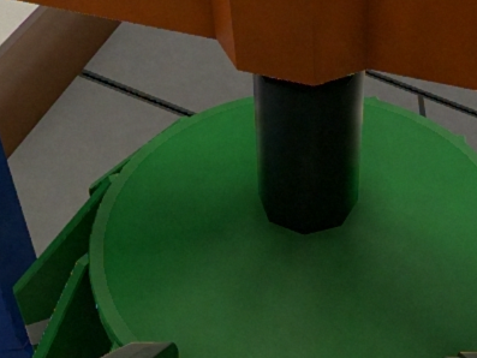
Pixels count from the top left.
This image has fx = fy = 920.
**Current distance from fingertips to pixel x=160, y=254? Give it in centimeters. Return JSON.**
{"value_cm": 3}

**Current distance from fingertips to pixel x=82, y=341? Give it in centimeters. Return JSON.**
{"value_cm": 5}

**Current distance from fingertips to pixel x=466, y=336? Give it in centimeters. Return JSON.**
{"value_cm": 3}

